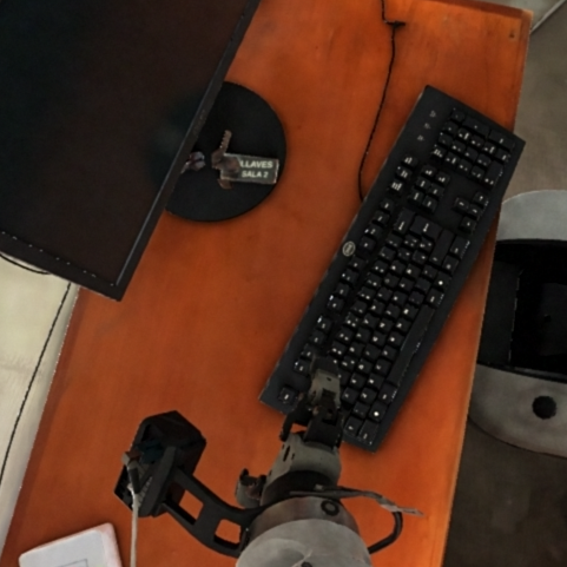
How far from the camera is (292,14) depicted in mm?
724

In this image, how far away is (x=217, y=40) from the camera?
60.2cm

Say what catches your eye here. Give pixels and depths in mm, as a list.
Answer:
- black keyboard (411,238): 582 mm

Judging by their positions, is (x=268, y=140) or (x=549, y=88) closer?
(x=268, y=140)

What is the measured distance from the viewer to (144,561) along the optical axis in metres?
0.572

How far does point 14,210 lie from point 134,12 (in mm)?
199

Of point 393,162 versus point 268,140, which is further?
point 268,140

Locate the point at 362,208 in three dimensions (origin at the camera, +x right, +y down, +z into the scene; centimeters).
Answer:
(11.0, -9.1, 60.5)

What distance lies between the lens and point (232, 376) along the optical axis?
23.98 inches

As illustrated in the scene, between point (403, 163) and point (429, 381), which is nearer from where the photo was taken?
point (429, 381)

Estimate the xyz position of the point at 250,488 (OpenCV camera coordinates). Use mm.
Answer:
(-21, 172, 388)

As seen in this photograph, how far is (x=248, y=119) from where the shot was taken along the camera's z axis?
2.240 ft

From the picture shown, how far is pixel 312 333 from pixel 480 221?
26.1 cm

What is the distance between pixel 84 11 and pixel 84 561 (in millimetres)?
539

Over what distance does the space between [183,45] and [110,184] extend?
16.6 centimetres

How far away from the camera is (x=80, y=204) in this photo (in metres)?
0.483

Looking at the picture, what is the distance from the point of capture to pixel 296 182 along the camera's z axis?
660 millimetres

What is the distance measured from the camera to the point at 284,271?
632mm
